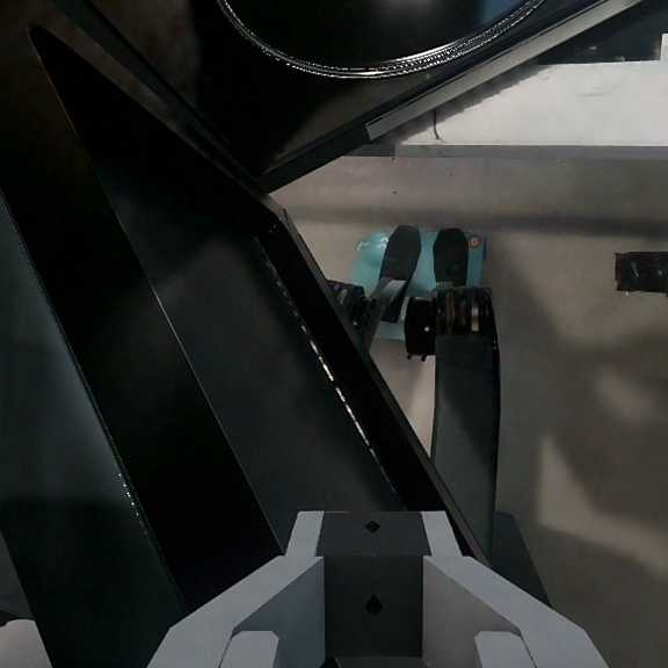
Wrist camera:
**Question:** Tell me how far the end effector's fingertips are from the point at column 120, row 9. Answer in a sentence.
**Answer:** Measured from the fingertips, the point at column 120, row 9 is 296 mm away.

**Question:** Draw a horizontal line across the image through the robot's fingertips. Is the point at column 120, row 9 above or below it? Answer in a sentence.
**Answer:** In the image, the point at column 120, row 9 is above the robot's fingertips.

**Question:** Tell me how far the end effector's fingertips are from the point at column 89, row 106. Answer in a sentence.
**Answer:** Measured from the fingertips, the point at column 89, row 106 is 200 mm away.

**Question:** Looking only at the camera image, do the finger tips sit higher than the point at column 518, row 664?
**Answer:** Yes.

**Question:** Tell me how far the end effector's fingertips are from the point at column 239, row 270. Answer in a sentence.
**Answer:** Measured from the fingertips, the point at column 239, row 270 is 214 mm away.

